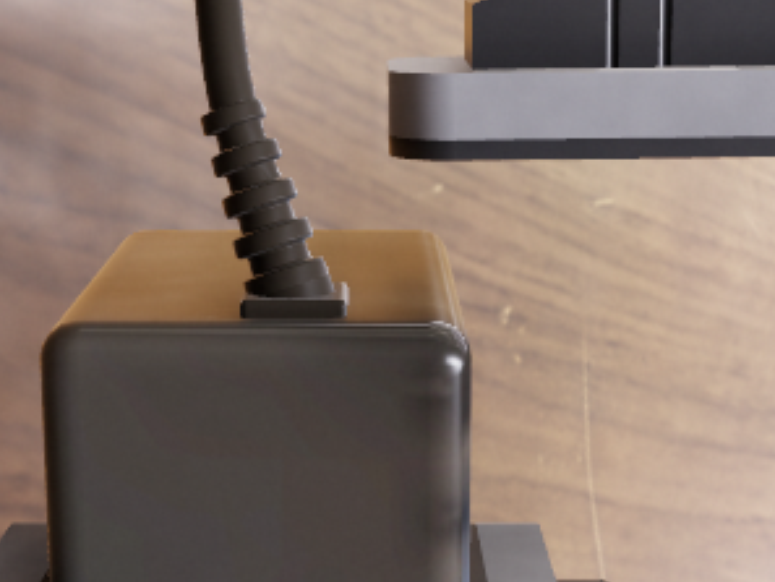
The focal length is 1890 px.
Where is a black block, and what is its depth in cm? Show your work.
Position in the image: (319, 374)
Edge pixels: (49, 555), (469, 555)
Span in the image = 469 − 49 = 420 px
Actual span ≈ 2.8 cm
Depth = focal length × actual span / span in the image = 1890 × 2.8 / 420 = 12.6 cm
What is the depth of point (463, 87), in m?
0.143
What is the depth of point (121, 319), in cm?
12.7
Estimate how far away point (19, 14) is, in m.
0.288
